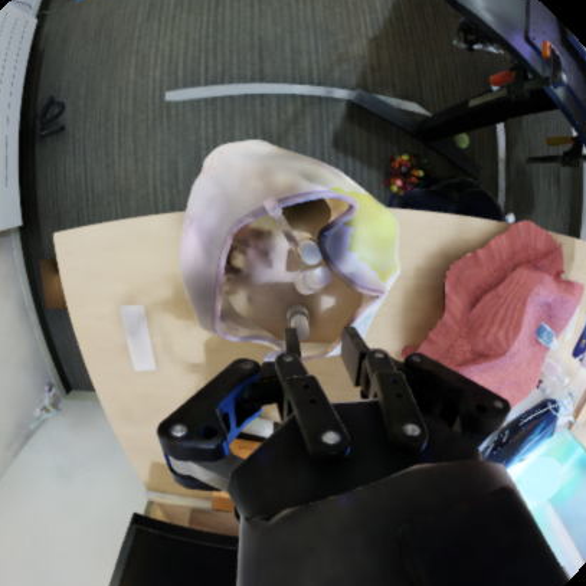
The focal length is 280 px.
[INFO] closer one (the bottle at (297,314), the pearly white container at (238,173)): The pearly white container
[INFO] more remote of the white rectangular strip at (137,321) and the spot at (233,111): The spot at (233,111)
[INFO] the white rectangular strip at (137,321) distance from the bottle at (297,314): 20.5cm
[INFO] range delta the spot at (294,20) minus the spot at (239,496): 67.8cm
